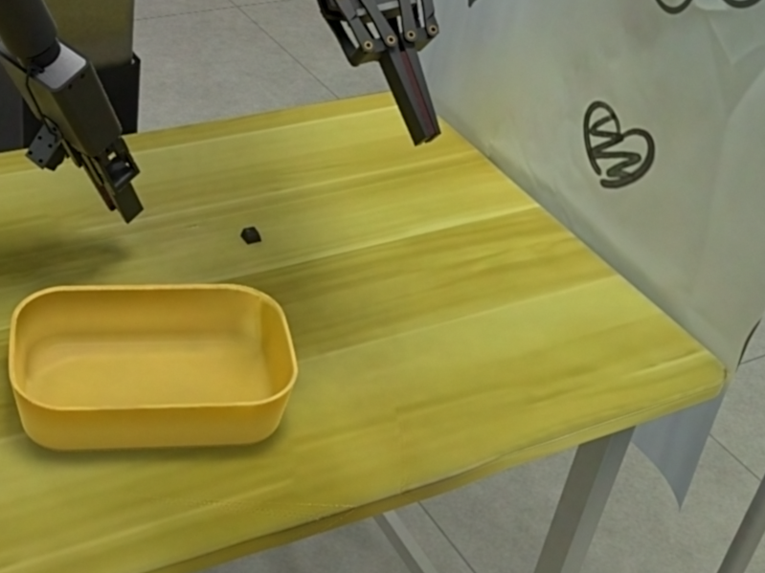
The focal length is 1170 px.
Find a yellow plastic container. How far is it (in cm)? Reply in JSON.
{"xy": [212, 359], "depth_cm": 108.8}
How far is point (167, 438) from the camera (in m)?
0.978
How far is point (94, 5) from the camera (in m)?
1.426
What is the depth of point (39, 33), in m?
0.952
